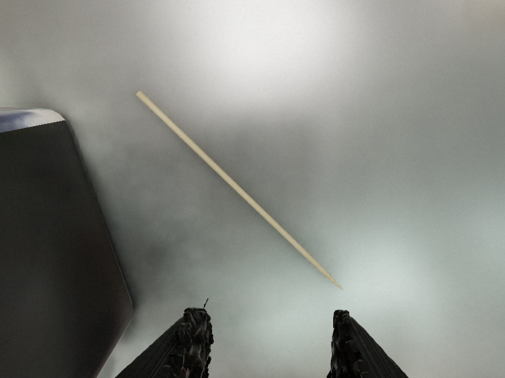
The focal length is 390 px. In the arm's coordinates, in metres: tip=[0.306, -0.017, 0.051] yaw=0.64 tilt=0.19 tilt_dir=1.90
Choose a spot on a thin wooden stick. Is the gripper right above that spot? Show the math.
Thin wooden stick: pixel (239, 189)
Where the gripper would land: (263, 200)
Gap right in the picture ≈ -0.012 m
Gap up in the picture ≈ 0.007 m
Picture right, in the arm's axes = (cos(yaw), sin(yaw)) = (cos(0.64), sin(0.64)) = (0.802, 0.597)
Picture up, in the arm's axes = (-sin(yaw), cos(yaw)) = (-0.597, 0.802)
Move = gap right × picture right + gap up × picture up = -0.012 × (0.802, 0.597) + 0.007 × (-0.597, 0.802) = (-0.014, -0.002) m
Goal = tip + move = (0.306, -0.017) + (-0.014, -0.002) = (0.292, -0.019) m
Distance to move = √((-0.014)² + (-0.002)²) = 0.014 m
Lined up (within 0.02 m)? 0.014 < 0.02, so yes
